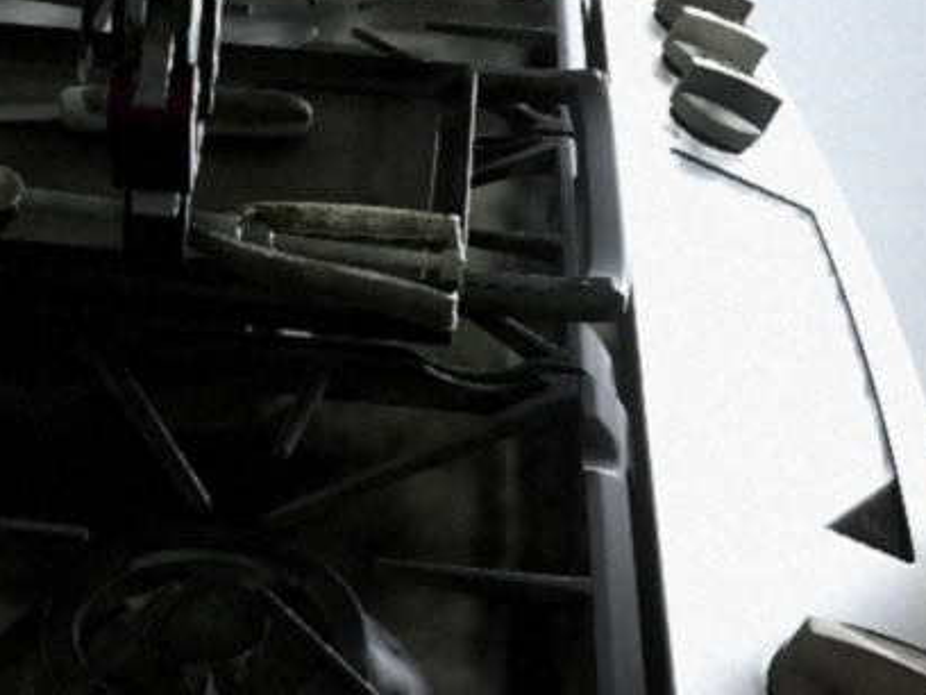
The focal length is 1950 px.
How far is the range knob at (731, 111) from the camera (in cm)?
104.4
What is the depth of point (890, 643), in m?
0.626
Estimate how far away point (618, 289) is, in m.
0.757
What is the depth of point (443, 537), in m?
0.794
